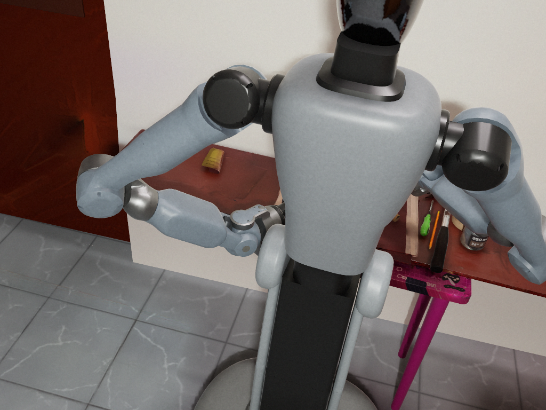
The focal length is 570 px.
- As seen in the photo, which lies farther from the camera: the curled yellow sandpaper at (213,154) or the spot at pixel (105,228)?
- In this photo, of the curled yellow sandpaper at (213,154) and the spot at pixel (105,228), the more distant one is the spot at pixel (105,228).
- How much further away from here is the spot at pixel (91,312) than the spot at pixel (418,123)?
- The front-to-back separation from the spot at pixel (418,123) back to the spot at pixel (91,312) is 1.27m.
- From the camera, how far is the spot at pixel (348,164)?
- The camera is separated from the spot at pixel (348,164) by 0.89m.
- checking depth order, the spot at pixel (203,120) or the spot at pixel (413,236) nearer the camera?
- Between the spot at pixel (203,120) and the spot at pixel (413,236), the one more in the foreground is the spot at pixel (203,120).
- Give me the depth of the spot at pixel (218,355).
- The spot at pixel (218,355) is at a depth of 2.01m.
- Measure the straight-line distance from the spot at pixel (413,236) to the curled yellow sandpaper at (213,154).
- The distance of the spot at pixel (413,236) from the curled yellow sandpaper at (213,154) is about 0.64m.
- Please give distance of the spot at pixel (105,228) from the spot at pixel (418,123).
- From the spot at pixel (105,228) to the spot at pixel (418,123) it is 1.80m.
